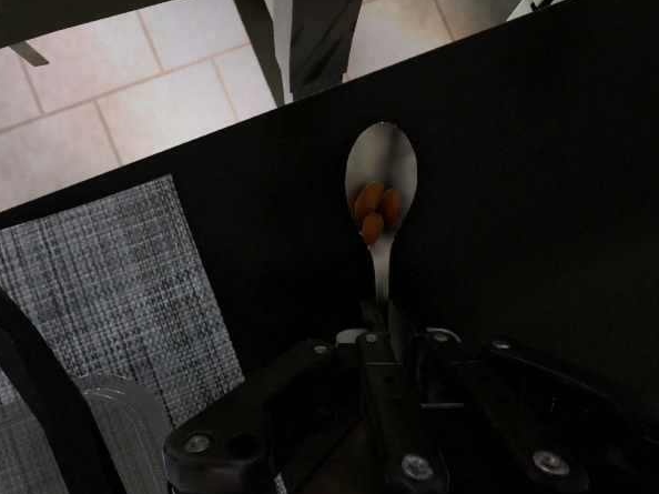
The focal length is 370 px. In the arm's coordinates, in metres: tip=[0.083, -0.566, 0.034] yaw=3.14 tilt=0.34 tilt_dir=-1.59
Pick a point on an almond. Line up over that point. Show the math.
Almond: pixel (362, 208)
Spot straight below the gripper: (376, 317)
Gap right in the image ≈ -0.008 m
Gap up in the image ≈ 0.051 m
Image right, in the arm's axes = (cos(yaw), sin(yaw)) = (cos(3.14), sin(3.14)) = (-1.000, 0.002)
Image up, in the arm's axes = (-sin(yaw), cos(yaw)) = (-0.002, -1.000)
Move = gap right × image right + gap up × image up = -0.008 × (-1.000, 0.002) + 0.051 × (-0.002, -1.000) = (0.008, -0.051) m
Target = tip + move = (0.083, -0.566) + (0.008, -0.051) = (0.091, -0.617) m
Distance to move = √(0.008² + (-0.051)²) = 0.052 m
Lined up before moving (within 0.02 m)? 0.052 ≥ 0.02, so no
